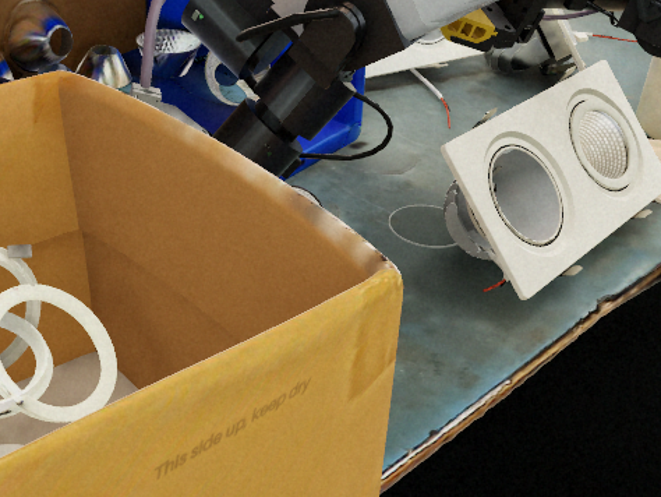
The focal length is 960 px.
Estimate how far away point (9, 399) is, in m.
0.538
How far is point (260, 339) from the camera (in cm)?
38.6
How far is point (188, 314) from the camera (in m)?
0.609
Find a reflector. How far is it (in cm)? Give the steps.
Position in the image: (21, 39)
Opposite edges: (13, 62), (59, 16)
Size in the image = √((59 − 13)² + (62 − 16)²) = 65 px
Physical size ≈ 6.9 cm
Distance = focal length × physical size / size in the image = 960 × 6.9 / 65 = 101.9 cm
